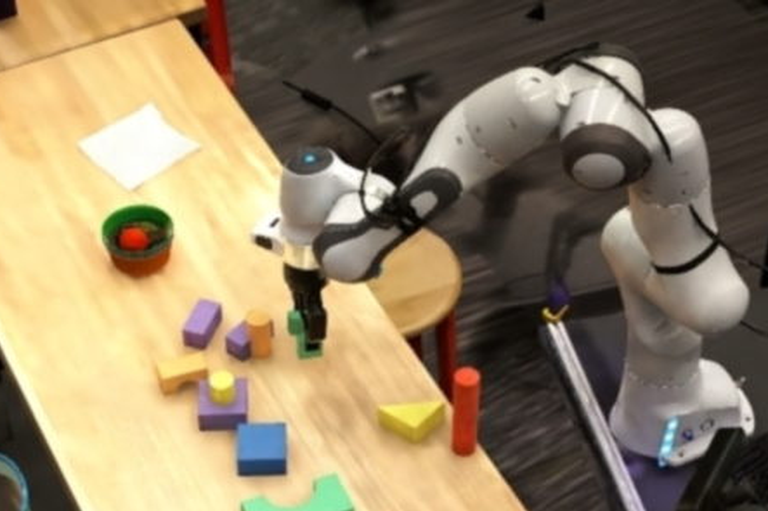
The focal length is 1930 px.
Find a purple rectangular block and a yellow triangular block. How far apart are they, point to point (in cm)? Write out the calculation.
Purple rectangular block: at (198, 331), depth: about 307.9 cm
Yellow triangular block: at (418, 418), depth: about 292.4 cm
Difference in the image plane: about 36.4 cm
Depth difference = 307.9 - 292.4 = 15.5 cm
Straight-line distance = sqrt(difference in the image plane^2 + depth difference^2) = sqrt(36.4^2 + 15.5^2) = 39.6 cm
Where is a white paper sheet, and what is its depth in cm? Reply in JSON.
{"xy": [132, 161], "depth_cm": 342.8}
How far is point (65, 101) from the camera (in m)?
3.561
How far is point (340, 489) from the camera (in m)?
2.839
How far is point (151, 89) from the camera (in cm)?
357.1
